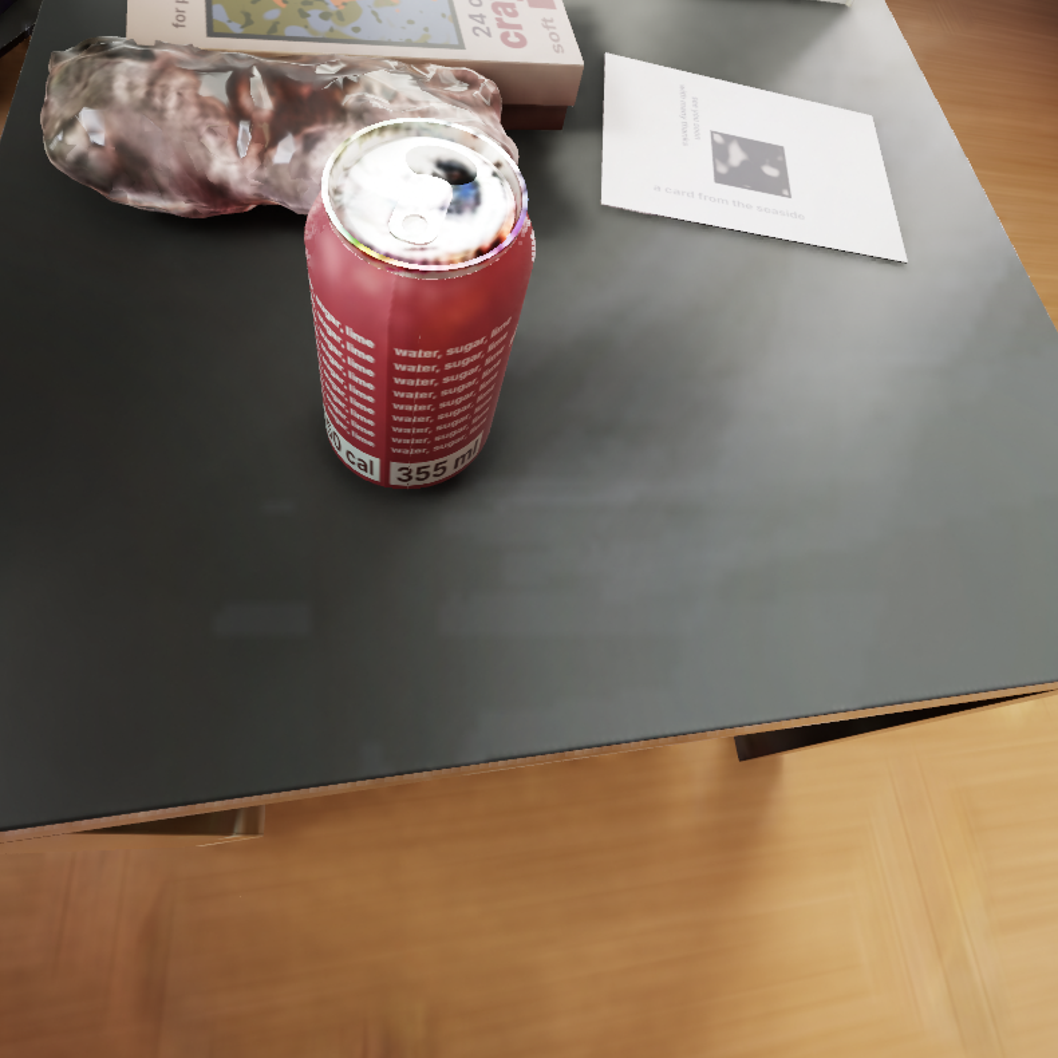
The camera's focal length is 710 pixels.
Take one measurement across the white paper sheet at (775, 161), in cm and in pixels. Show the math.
Actual size ≈ 18.4 cm
Opposite edges: (602, 128), (887, 183)
Size in the image = √((887 - 602)² + (183 - 128)²) = 290 px
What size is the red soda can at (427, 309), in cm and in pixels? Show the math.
Actual size ≈ 12.3 cm
Opposite edges: (405, 117), (447, 479)
Size in the image = √((447 - 405)² + (479 - 117)²) = 364 px
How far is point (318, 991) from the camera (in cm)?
56.9
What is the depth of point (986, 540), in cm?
33.8
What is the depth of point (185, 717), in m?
0.229
